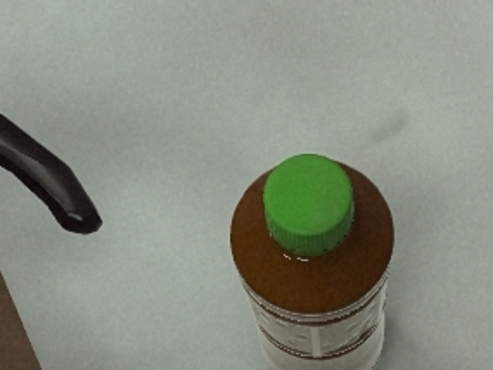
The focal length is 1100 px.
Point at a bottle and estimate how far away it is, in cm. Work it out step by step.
Location: (338, 298)
Edges: (239, 278), (387, 278)
Size in pixels = 387 - 239 = 148 px
Actual size ≈ 5.5 cm
Distance from the camera = focal length × actual size / size in pixels = 1100 × 5.5 / 148 = 40.9 cm
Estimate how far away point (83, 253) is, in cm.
59.4
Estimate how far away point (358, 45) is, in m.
0.623
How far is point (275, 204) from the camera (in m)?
0.369
